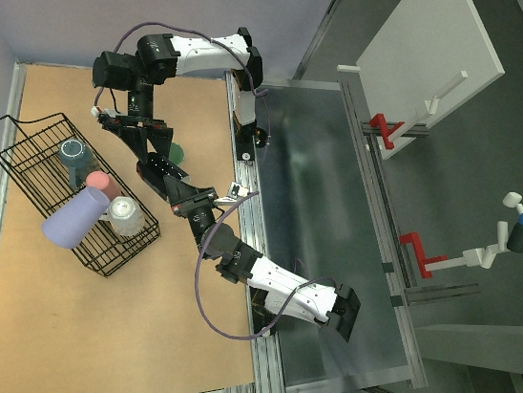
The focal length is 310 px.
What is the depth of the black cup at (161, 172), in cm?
72.3
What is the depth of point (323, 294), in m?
0.614
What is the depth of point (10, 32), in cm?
100.7
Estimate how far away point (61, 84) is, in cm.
108.3
